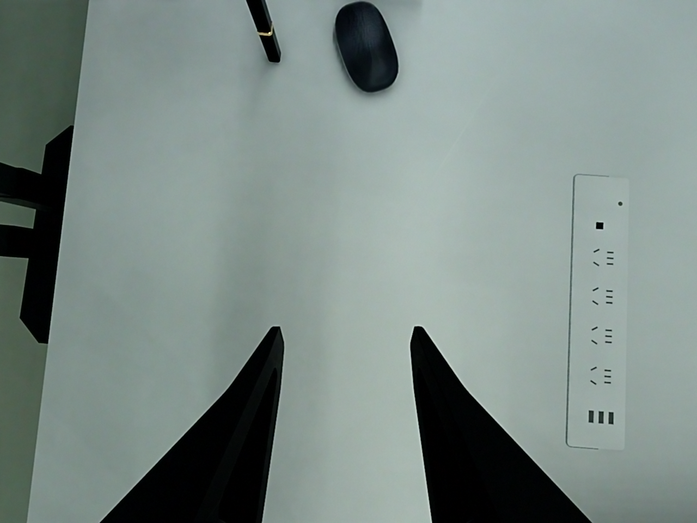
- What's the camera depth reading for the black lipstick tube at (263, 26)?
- 30.2 cm
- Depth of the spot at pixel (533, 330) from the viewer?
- 33.3 cm
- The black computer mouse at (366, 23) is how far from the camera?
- 33.0 cm
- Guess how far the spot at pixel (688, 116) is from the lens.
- 34.6 cm
